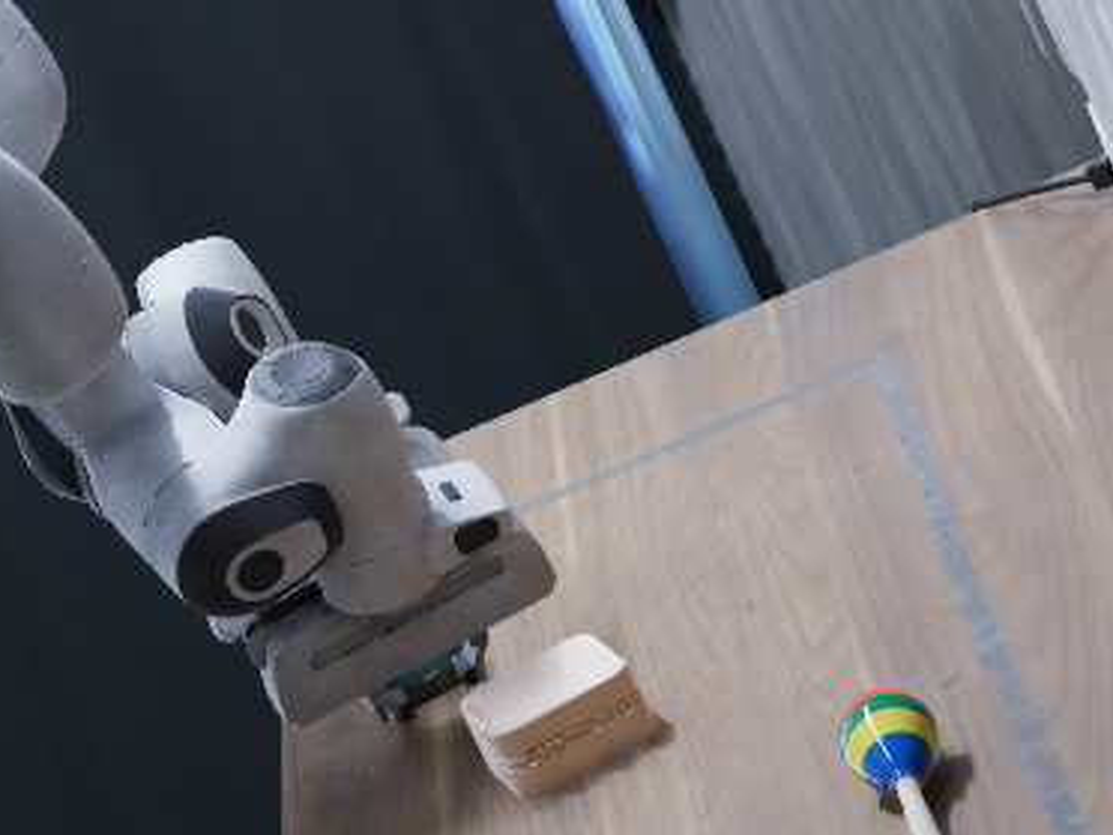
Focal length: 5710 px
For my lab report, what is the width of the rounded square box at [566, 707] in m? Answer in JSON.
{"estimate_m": 0.11}
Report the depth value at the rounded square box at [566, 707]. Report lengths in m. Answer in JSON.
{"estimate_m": 3.53}
